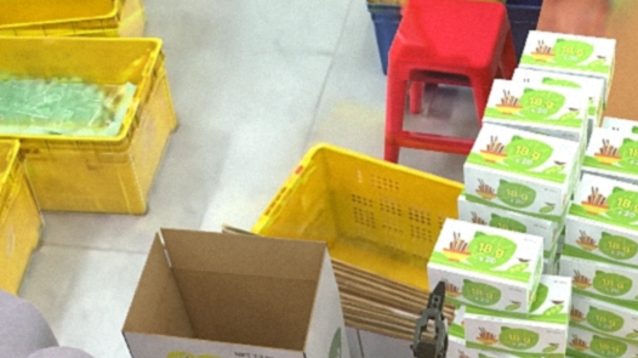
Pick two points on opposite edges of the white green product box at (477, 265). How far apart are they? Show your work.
Real size ~ 15.3 cm
Edge pixels: (431, 255), (539, 279)
Apparent size = sqrt((539 - 431)**2 + (279 - 255)**2) = 111 px
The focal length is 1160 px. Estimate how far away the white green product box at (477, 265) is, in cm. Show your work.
Depth = focal length * real size / apparent size = 1160 * 15.3 / 111 = 159.9 cm
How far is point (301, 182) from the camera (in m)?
2.58
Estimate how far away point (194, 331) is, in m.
2.15
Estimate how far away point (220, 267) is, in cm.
199.7
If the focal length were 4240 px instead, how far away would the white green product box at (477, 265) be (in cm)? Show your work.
Depth = focal length * real size / apparent size = 4240 * 15.3 / 111 = 584.4 cm
